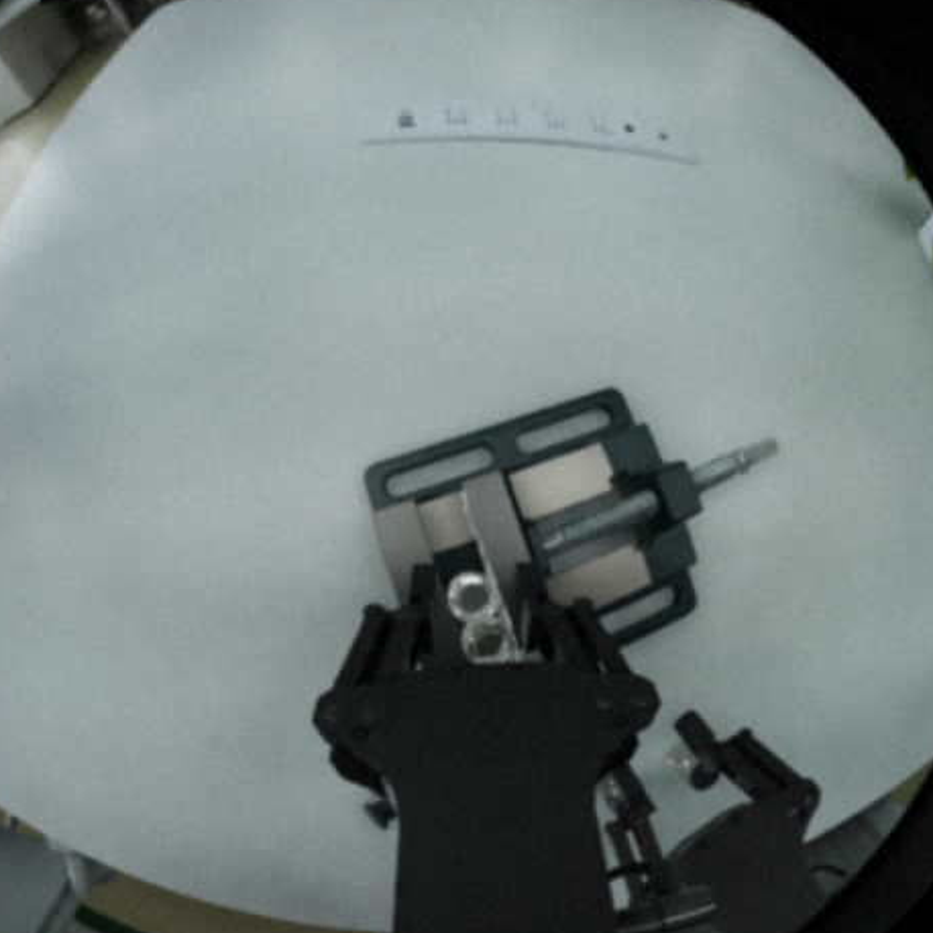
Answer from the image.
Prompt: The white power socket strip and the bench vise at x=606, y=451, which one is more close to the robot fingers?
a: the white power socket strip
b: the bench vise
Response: b

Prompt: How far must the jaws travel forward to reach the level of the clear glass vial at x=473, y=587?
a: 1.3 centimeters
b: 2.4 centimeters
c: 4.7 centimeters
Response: b

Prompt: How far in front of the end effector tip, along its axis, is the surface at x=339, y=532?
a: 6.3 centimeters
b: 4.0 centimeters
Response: a

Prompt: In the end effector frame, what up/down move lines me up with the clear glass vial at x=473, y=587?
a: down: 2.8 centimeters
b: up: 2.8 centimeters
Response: a

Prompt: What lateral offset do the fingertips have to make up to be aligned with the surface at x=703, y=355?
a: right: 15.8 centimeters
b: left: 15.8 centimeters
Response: a

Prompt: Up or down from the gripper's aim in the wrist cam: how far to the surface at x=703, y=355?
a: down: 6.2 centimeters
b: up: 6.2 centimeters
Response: b

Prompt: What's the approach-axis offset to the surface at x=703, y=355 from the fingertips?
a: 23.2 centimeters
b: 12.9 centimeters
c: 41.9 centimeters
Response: b

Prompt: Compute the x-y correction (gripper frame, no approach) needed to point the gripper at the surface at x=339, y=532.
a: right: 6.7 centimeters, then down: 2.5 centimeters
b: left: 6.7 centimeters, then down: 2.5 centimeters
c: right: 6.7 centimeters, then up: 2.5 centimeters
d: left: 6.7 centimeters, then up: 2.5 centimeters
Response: b

